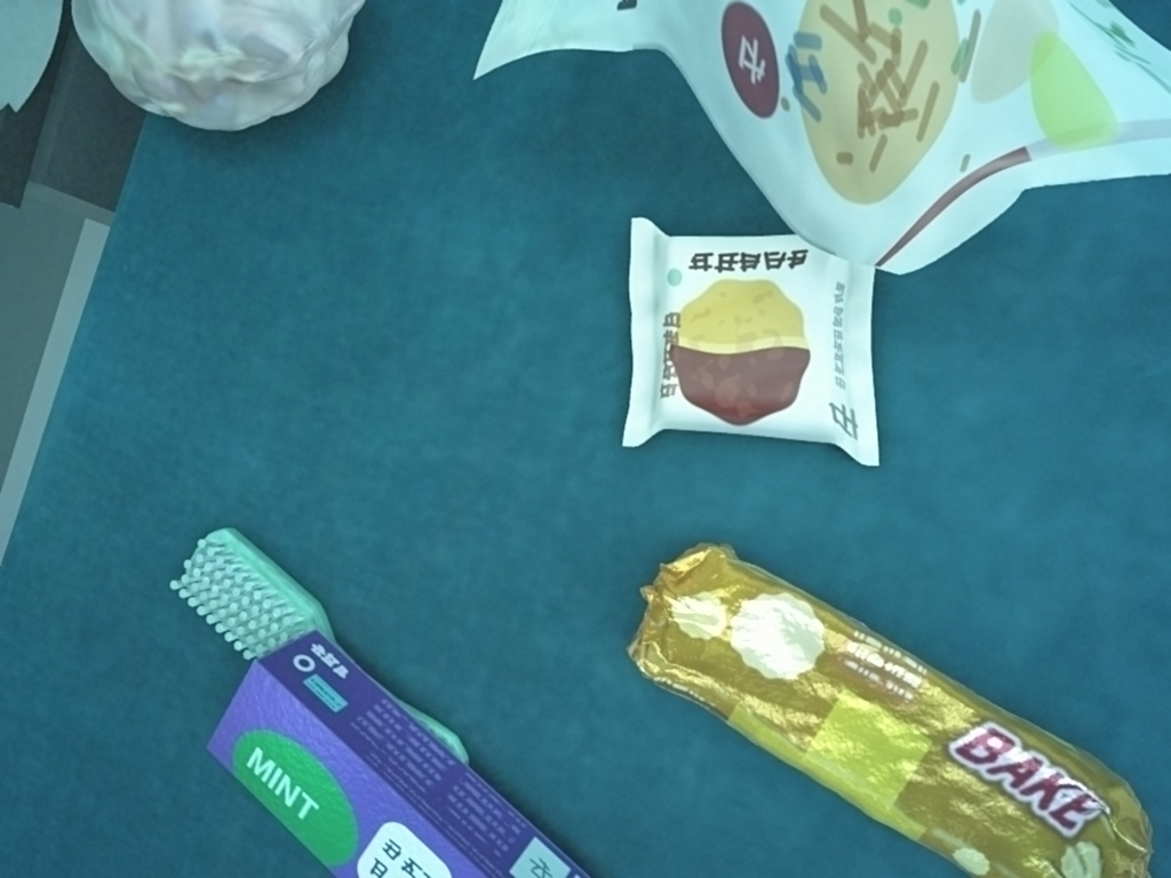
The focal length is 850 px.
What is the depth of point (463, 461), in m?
0.370
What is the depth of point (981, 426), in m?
0.320
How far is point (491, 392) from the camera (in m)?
0.368
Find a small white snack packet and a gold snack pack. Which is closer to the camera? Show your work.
Small white snack packet: at (751, 297), depth ≈ 31.9 cm
Gold snack pack: at (934, 765), depth ≈ 26.7 cm
Depths: 26.7 < 31.9
Closer to the camera: gold snack pack
